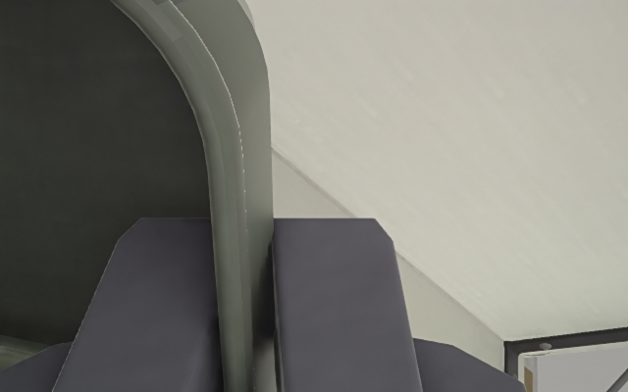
**Question:** How do the surface at (72,272) and the surface at (149,59) compare, which is closer to the camera?
**Answer:** surface at (149,59)

**Question:** Hey, which is nearer the camera, the surface at (186,195) or the surface at (455,196)?
**Answer:** surface at (186,195)

**Question:** So how far away from us is the surface at (476,258) in this picture in inches? Roughly is fine.
**Answer:** 16

**Question:** what is distance of the surface at (382,291) to the camera
Measure in inches. Roughly is fine.
**Answer:** 3

